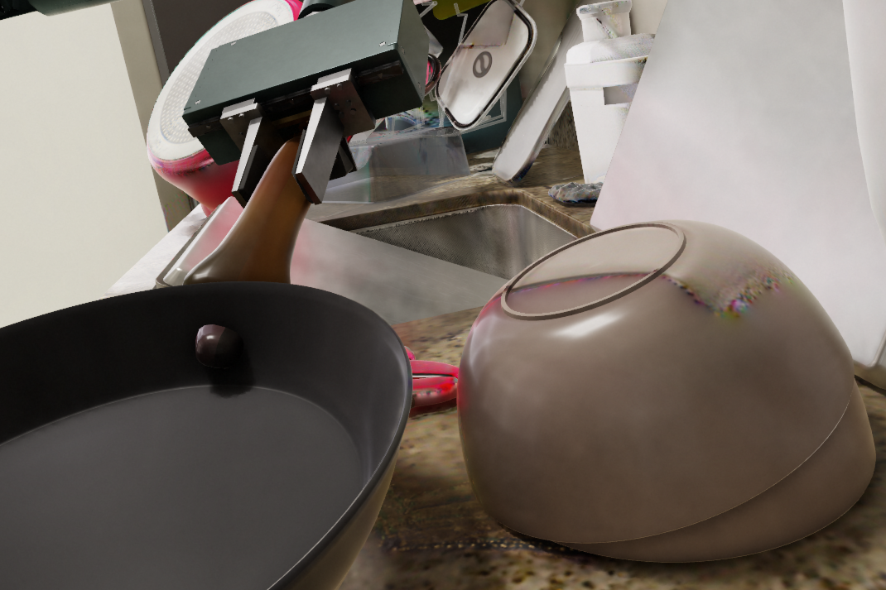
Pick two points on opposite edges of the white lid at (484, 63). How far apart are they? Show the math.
Physical size: about 17.6 cm
Edge pixels: (447, 116), (523, 8)
Size in the image = sqrt((523 - 447)^2 + (116 - 8)^2) = 132 px
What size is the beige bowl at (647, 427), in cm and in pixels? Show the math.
Physical size: about 12.9 cm
Edge pixels: (460, 439), (829, 316)
Size in the image = sqrt((829 - 460)^2 + (439 - 316)^2) = 389 px
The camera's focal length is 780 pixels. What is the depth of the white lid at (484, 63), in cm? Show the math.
Depth = focal length * physical size / size in the image = 780 * 17.6 / 132 = 104.0 cm
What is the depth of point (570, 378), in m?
0.236
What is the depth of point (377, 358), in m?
0.291
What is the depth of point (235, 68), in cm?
52.2
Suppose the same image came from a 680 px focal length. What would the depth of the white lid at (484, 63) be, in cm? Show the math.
Depth = focal length * physical size / size in the image = 680 * 17.6 / 132 = 90.7 cm
